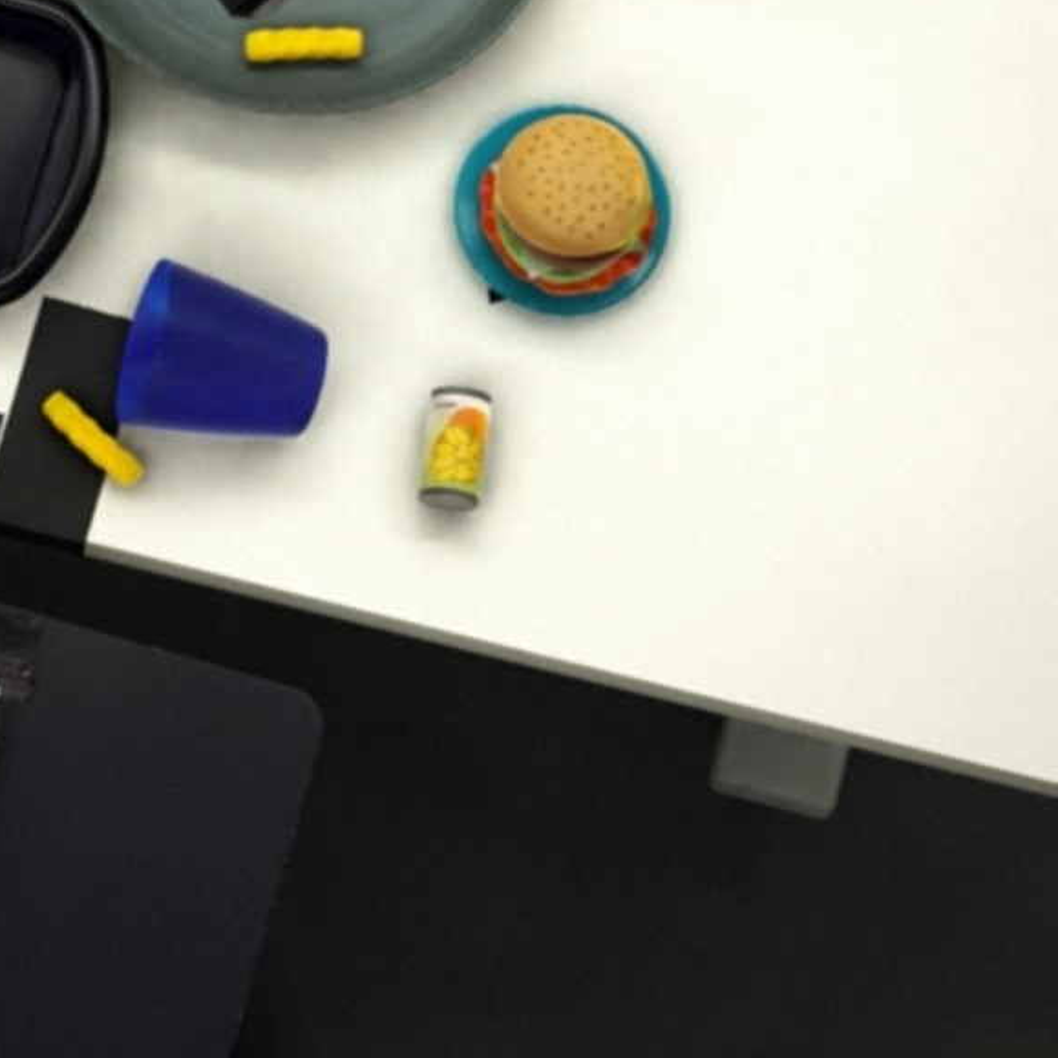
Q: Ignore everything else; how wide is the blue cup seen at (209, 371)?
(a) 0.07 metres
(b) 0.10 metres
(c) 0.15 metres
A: a
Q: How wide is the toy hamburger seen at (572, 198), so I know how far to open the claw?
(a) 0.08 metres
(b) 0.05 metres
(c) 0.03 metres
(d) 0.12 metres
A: a
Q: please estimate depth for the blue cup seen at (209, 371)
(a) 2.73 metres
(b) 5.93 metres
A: a
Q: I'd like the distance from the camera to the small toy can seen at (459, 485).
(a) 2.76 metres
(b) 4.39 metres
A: a
